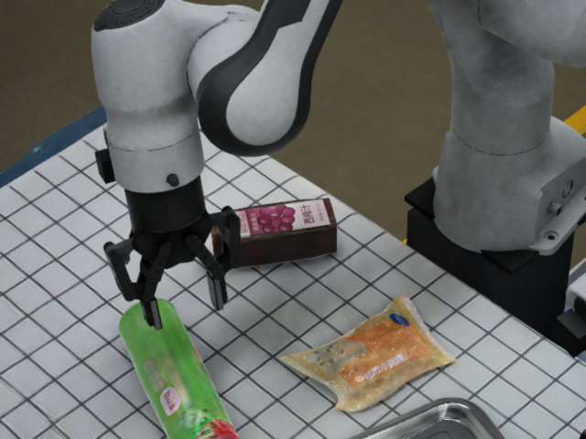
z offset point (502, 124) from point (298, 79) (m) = 0.34
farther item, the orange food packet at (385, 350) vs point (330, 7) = orange food packet at (385, 350)
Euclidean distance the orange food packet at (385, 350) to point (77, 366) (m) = 0.33
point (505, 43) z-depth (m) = 1.89
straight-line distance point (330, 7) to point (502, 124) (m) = 0.41
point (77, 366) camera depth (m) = 1.91
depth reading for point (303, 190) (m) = 2.10
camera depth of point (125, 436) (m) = 1.84
